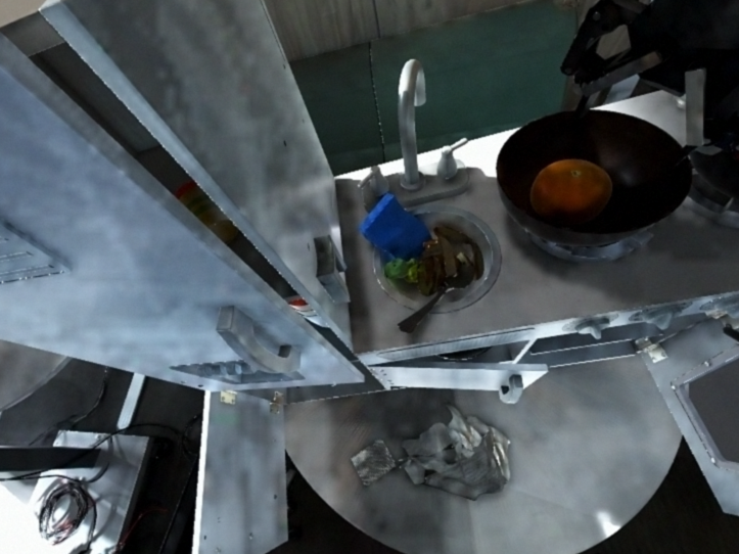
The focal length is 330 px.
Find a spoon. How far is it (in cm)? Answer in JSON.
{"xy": [419, 315], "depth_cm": 38.8}
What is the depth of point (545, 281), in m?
0.389
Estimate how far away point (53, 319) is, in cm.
23.8
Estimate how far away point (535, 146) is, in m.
0.415
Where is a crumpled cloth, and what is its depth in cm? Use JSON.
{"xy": [469, 459], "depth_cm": 63.9}
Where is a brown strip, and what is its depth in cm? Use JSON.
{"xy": [476, 265], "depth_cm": 44.9}
